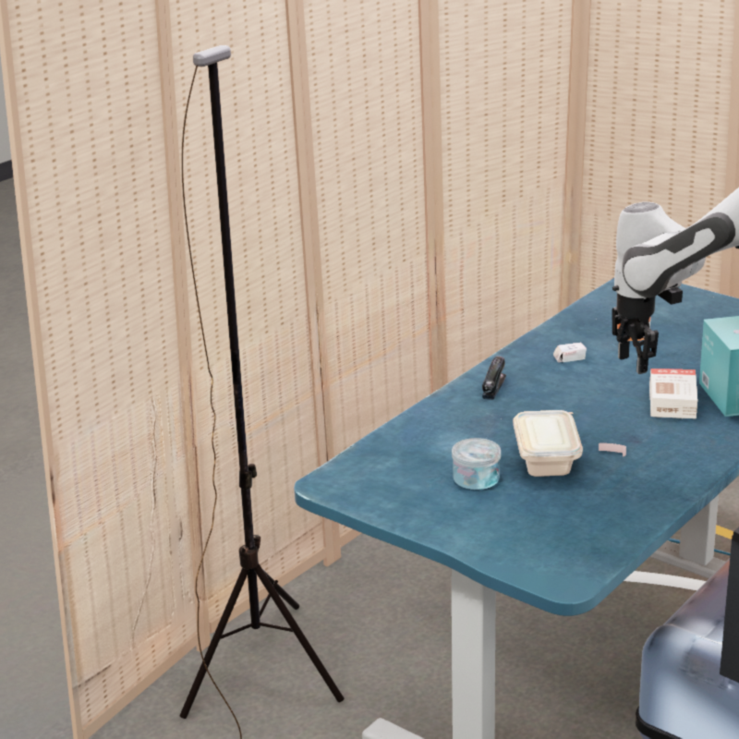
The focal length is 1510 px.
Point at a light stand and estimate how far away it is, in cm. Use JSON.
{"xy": [251, 571], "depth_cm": 355.2}
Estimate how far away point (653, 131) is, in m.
4.20
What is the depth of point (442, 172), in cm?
406.1
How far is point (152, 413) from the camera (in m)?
3.37
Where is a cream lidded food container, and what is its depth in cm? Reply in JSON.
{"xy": [562, 463], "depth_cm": 308.1}
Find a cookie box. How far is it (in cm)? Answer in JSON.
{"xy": [680, 398], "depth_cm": 329.6}
